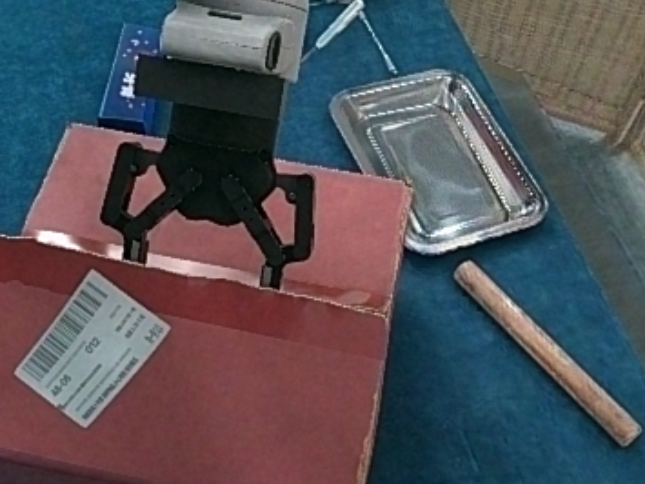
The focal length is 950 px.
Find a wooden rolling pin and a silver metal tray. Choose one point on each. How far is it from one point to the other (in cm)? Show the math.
Wooden rolling pin: pixel (493, 301), depth ≈ 98.2 cm
Silver metal tray: pixel (475, 191), depth ≈ 109.1 cm
Offset across the image ≈ 12.4 cm
Depth offset = 109.1 - 98.2 = 10.9 cm
Straight-line distance = sqrt(offset across the image^2 + depth offset^2) = sqrt(12.4^2 + 10.9^2) = 16.5 cm
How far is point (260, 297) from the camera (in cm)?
65.0
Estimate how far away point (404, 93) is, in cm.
115.5
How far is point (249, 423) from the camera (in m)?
0.675
